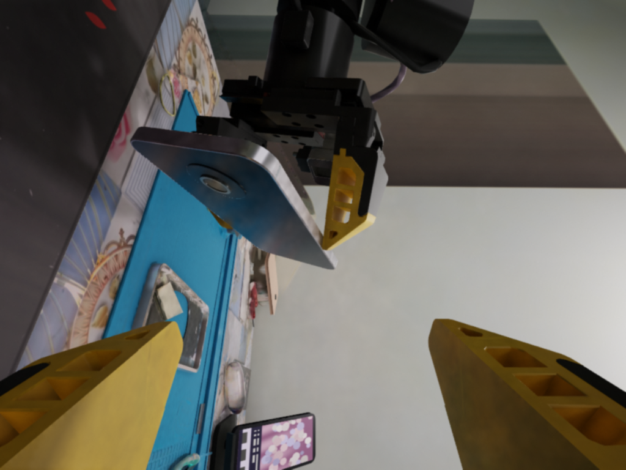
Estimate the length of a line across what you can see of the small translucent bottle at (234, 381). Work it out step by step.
Real size ≈ 9.1 cm
Endpoints: (233, 361), (236, 414)
Apparent size = √((236 − 233)² + (414 − 361)²) = 53 px
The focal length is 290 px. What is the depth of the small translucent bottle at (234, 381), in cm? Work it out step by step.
Distance from the camera = focal length × real size ÷ apparent size = 290 × 9.1 ÷ 53 = 49.8 cm
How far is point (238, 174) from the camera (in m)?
0.127
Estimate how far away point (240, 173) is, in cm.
12.5
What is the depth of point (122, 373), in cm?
7.9
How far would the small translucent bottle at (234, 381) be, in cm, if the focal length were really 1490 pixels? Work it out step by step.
Distance from the camera = focal length × real size ÷ apparent size = 1490 × 9.1 ÷ 53 = 255.8 cm
